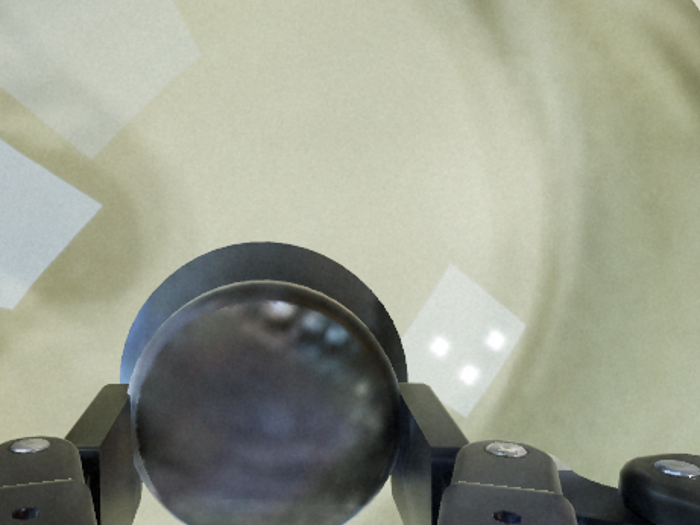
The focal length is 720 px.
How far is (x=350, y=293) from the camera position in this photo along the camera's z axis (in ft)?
0.48

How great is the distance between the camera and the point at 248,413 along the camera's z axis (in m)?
0.12

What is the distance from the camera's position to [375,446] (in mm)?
125

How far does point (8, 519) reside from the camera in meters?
0.06

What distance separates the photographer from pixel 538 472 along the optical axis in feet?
0.28

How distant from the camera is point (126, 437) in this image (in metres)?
0.12

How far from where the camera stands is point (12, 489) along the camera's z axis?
64mm

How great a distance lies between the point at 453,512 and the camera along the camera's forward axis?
6.5 centimetres

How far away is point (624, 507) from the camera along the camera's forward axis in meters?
0.09
